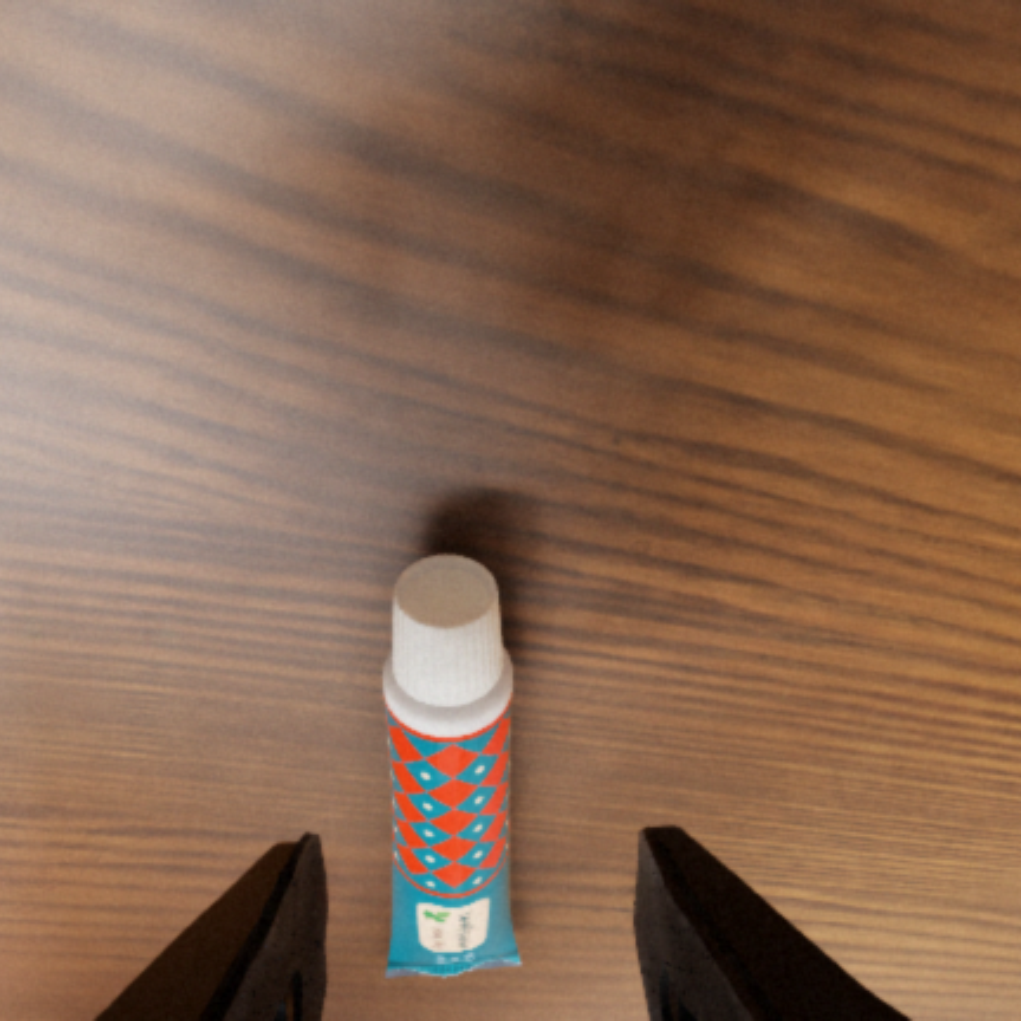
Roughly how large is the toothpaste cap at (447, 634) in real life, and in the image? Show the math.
Real size ≈ 2.3 cm
Opposite edges: (447, 555), (447, 706)
Size in pixels = 706 − 555 = 151 px
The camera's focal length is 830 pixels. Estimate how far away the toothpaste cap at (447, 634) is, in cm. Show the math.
Depth = focal length × real size / size in pixels = 830 × 2.3 / 151 = 12.6 cm
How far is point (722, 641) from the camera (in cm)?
15.3
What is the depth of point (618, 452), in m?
0.12
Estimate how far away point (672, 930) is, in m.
0.07
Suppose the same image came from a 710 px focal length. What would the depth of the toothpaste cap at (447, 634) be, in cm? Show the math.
Depth = focal length × real size / size in pixels = 710 × 2.3 / 151 = 10.8 cm
